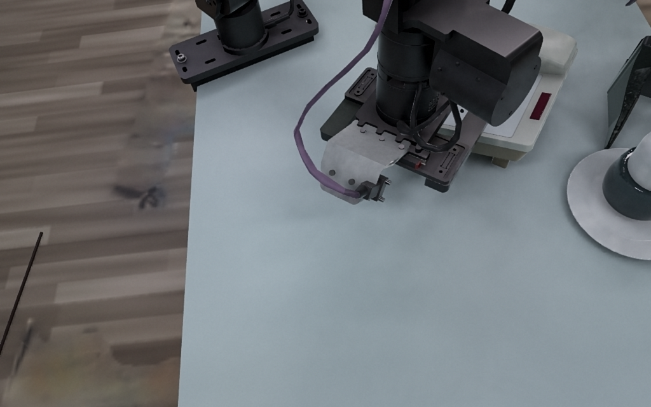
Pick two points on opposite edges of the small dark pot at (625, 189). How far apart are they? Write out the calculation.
Physical size ≈ 6.5 cm
Endpoints: (616, 159), (635, 219)
Size in the image = √((635 - 616)² + (219 - 159)²) = 63 px
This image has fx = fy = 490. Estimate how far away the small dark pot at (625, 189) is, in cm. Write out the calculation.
Distance from the camera = focal length · physical size / size in the image = 490 · 6.5 / 63 = 50.6 cm
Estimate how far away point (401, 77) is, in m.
0.41
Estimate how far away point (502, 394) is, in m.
0.45
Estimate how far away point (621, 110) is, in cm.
53.1
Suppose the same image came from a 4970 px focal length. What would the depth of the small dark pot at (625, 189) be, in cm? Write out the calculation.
Distance from the camera = focal length · physical size / size in the image = 4970 · 6.5 / 63 = 512.8 cm
